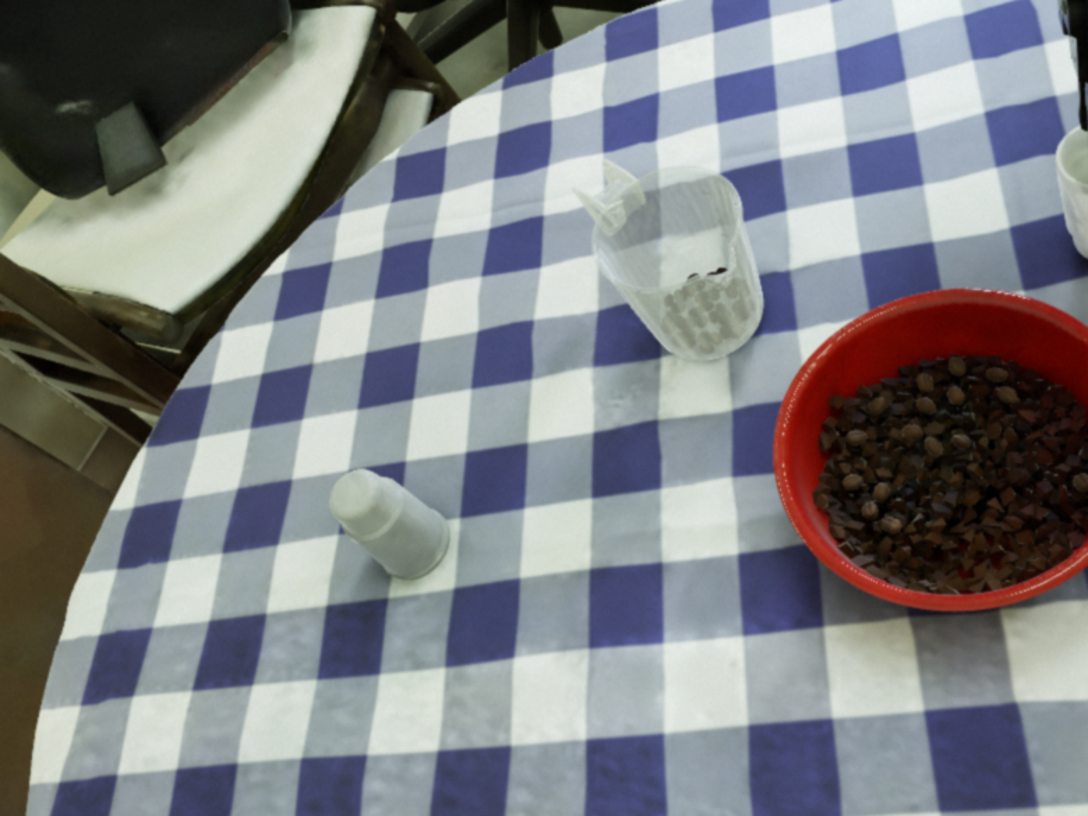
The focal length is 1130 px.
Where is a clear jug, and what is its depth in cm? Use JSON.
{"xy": [698, 311], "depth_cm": 59.2}
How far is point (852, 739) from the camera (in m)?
0.508
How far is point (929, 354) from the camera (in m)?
0.567
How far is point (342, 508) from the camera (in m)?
0.587
